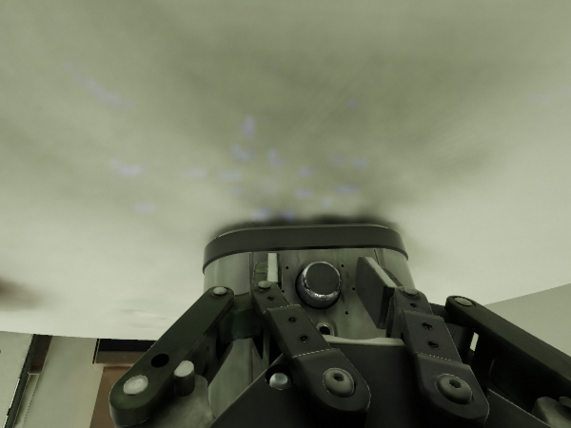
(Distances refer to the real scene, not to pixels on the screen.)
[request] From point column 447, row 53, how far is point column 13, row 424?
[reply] 139.0cm.
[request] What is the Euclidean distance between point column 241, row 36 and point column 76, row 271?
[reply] 25.5cm.
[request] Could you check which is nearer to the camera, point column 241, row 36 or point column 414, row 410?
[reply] Point column 414, row 410.
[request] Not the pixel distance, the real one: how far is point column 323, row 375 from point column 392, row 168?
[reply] 12.0cm.
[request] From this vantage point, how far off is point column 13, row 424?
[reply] 82.6cm.
